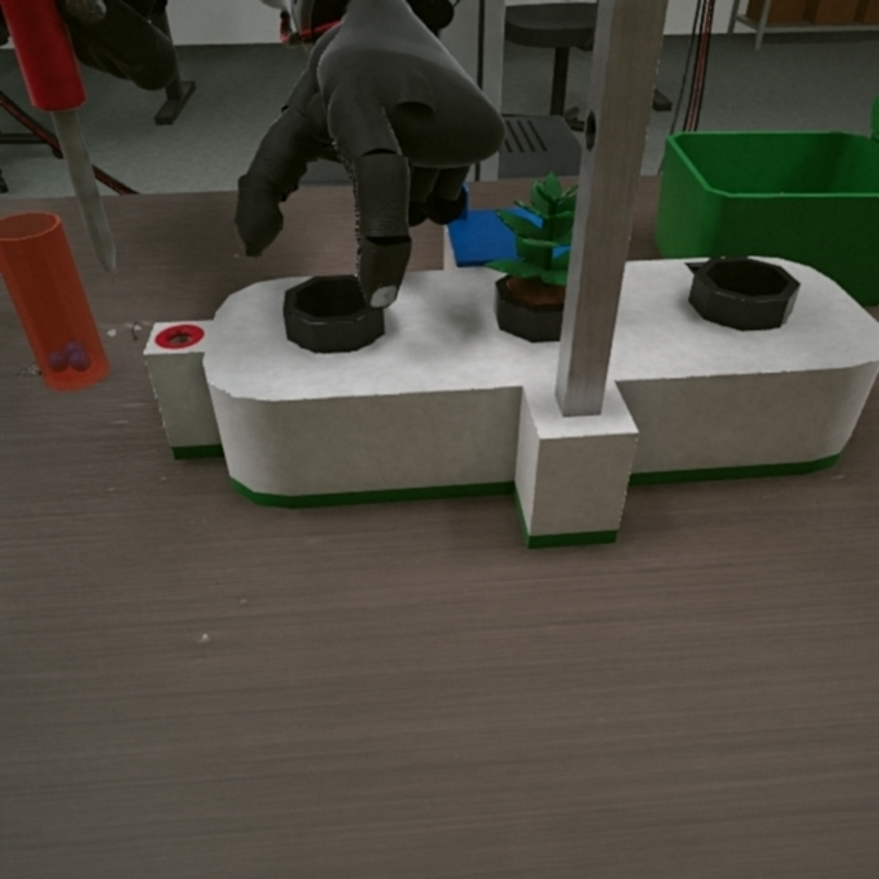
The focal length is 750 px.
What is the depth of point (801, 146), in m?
0.55
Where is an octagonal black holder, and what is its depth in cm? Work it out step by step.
Location: (751, 280)
Edges: (692, 281), (793, 306)
Size in pixels = √((793 - 692)² + (306 - 281)²) = 104 px
True size ≈ 4.8 cm
Distance = focal length · true size / size in pixels = 750 · 4.8 / 104 = 34.6 cm
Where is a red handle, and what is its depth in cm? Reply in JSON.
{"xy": [48, 70], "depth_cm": 27.3}
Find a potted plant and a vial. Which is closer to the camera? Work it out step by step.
Potted plant: pixel (525, 293), depth ≈ 35.2 cm
Vial: pixel (63, 302), depth ≈ 40.4 cm
Compare the depths: 35.2 < 40.4
Closer: potted plant
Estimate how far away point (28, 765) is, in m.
0.26
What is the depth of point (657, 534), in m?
0.34
